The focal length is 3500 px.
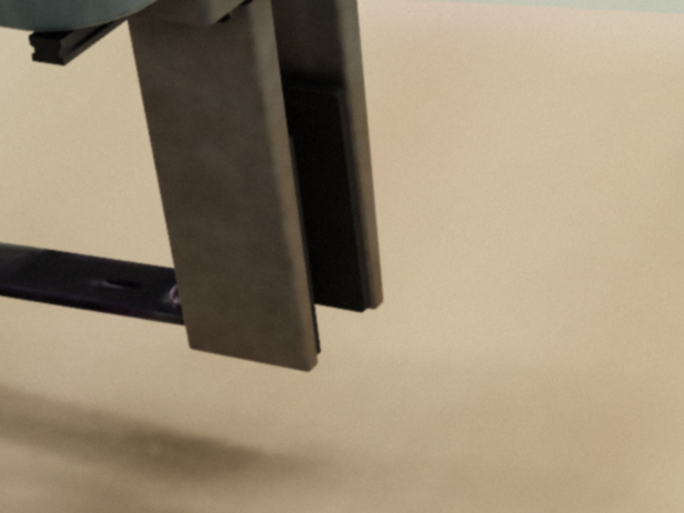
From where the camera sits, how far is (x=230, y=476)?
75.7cm

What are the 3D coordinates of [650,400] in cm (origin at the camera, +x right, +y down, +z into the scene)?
(6.8, 3.2, 77.1)

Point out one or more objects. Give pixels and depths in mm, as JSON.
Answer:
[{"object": "black strap", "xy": [74, 273], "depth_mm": 767}]

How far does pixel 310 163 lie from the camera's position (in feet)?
2.39

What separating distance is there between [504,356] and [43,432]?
0.10 metres

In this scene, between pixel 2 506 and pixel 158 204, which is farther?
pixel 158 204

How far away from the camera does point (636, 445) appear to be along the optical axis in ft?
2.48

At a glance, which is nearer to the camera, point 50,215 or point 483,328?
point 483,328

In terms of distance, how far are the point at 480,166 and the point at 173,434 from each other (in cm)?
14.0

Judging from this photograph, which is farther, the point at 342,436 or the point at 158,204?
the point at 158,204

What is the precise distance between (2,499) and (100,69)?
21.5cm

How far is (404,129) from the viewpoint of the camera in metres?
0.90

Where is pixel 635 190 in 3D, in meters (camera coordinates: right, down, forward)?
(0.072, -0.016, 0.858)

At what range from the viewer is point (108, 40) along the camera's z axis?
37.81 inches

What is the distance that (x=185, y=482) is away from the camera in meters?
0.76

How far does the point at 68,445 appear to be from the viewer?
0.77 meters

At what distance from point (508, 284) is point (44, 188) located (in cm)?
13.2

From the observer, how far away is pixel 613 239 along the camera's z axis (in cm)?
83.7
